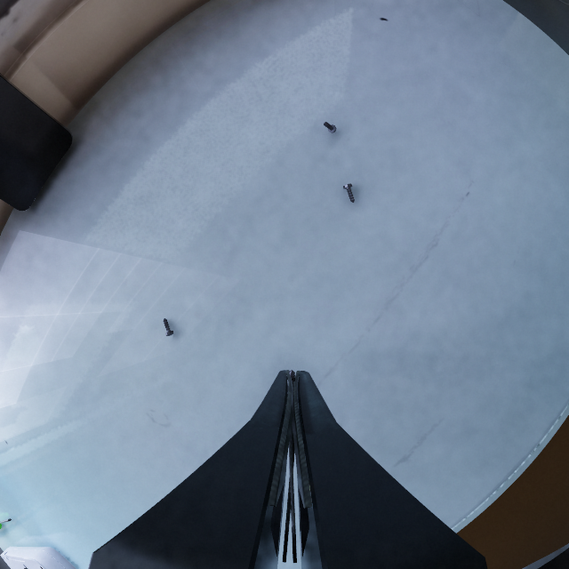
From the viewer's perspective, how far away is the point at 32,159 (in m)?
0.13

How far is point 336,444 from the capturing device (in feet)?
0.17

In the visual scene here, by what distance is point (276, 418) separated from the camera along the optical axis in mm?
61

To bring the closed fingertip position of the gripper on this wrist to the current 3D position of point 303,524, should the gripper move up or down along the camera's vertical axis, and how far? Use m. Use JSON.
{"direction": "down", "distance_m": 0.032}

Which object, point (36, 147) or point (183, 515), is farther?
point (36, 147)

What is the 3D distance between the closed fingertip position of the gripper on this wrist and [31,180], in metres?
0.22

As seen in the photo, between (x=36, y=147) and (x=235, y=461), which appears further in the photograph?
(x=36, y=147)

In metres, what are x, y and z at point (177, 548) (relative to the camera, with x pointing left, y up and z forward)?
(0.013, -0.033, 0.023)

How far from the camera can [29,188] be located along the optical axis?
0.463 ft

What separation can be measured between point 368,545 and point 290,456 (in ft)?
0.18

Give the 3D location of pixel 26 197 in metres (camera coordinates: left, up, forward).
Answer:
(0.190, 0.064, 0.142)

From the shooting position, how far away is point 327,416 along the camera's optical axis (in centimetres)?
6.2

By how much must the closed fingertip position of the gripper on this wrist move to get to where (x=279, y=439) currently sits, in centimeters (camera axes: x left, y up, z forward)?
(0.3, 0.3, -4.1)

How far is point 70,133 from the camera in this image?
141 mm

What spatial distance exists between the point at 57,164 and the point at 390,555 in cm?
24.6

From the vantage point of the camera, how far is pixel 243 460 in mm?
45

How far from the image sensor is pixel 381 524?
2.8cm

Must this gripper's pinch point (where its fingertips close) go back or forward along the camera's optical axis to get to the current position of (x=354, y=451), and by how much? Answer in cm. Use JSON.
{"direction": "back", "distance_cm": 4.7}

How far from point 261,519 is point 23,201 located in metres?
0.24

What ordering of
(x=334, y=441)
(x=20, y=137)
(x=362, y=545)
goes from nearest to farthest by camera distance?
(x=362, y=545)
(x=334, y=441)
(x=20, y=137)

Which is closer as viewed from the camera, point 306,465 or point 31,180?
point 306,465

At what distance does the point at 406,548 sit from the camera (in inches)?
0.89

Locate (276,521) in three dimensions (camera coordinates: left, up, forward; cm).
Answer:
(0.2, -6.7, 6.1)

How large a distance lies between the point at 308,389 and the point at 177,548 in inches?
2.30

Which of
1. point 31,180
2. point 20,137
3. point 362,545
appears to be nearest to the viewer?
point 362,545
